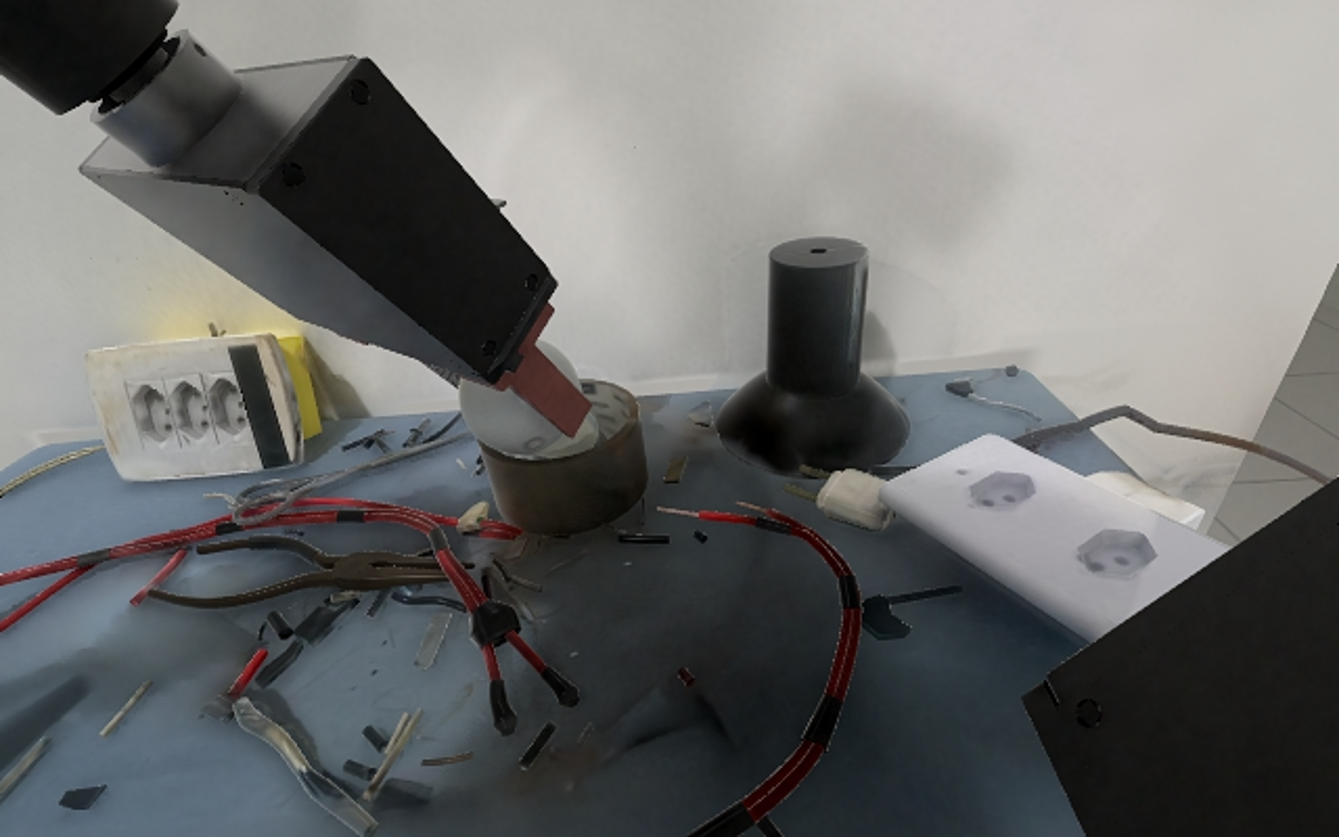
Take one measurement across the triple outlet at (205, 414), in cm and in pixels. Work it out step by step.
Physical span ≈ 8.5 cm
Opposite edges: (189, 339), (219, 474)
Span in pixels = √((219 - 189)² + (474 - 339)²) = 138 px
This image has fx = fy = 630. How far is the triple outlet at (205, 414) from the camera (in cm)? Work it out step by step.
Depth = focal length · physical span / span in pixels = 630 · 8.5 / 138 = 38.8 cm
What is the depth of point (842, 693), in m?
0.225
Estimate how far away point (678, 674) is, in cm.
24.4
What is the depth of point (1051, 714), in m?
0.111
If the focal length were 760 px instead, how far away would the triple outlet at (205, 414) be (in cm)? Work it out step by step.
Depth = focal length · physical span / span in pixels = 760 · 8.5 / 138 = 46.8 cm
